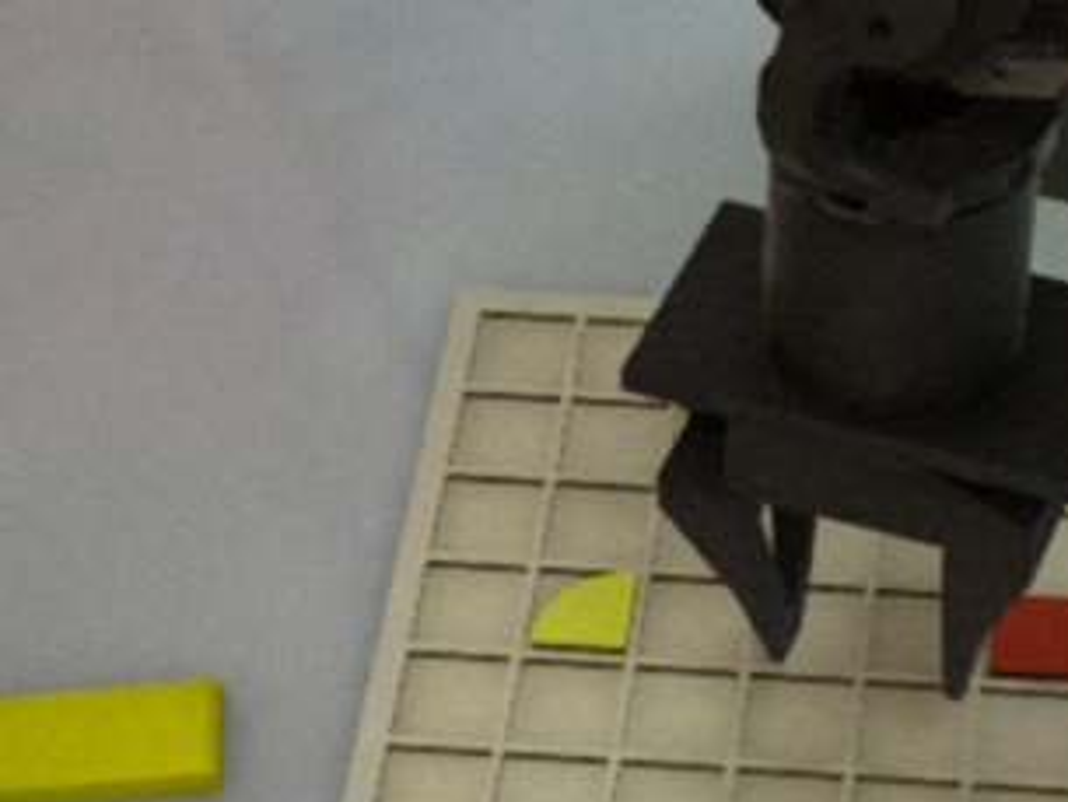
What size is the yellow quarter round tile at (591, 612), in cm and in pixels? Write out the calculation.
True size ~ 2.3 cm
Edge pixels: (543, 612), (633, 612)
Size in the image = 633 - 543 = 90 px
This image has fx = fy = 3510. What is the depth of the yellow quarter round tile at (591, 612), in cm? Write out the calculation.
Depth = focal length * true size / size in the image = 3510 * 2.3 / 90 = 89.7 cm
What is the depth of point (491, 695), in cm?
89.1
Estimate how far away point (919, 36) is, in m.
0.667
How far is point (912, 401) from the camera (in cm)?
74.3
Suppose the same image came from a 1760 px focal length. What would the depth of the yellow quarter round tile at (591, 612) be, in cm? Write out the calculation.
Depth = focal length * true size / size in the image = 1760 * 2.3 / 90 = 45.0 cm
